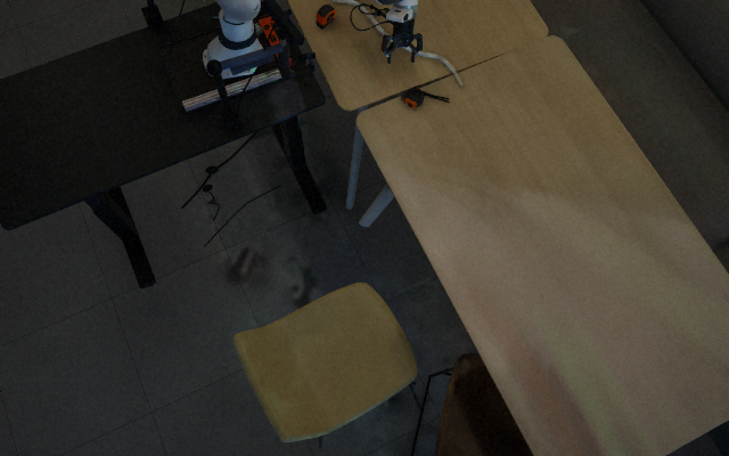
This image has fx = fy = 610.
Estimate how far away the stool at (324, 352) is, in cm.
216.9
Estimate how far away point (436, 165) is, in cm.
221.2
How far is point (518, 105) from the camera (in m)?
2.31
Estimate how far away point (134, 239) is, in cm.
306.3
